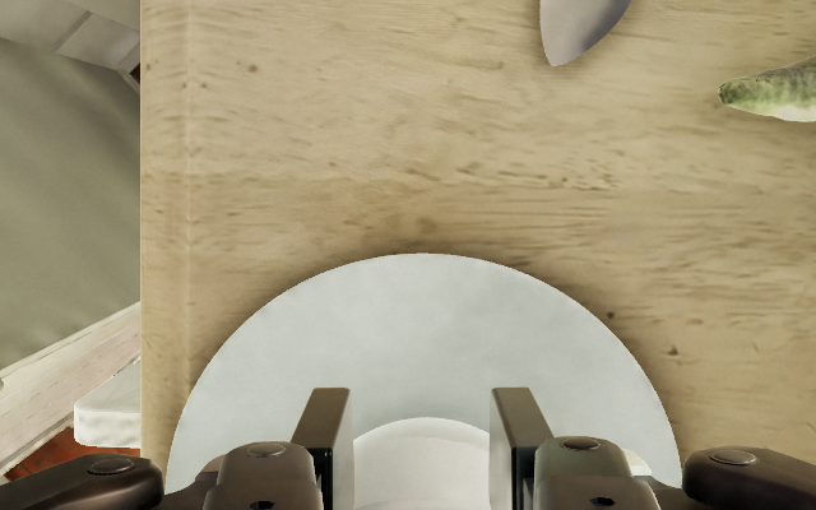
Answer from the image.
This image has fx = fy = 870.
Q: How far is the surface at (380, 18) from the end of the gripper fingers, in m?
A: around 0.175m
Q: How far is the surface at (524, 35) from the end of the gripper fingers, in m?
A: around 0.174m
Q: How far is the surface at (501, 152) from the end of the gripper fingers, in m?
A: around 0.155m
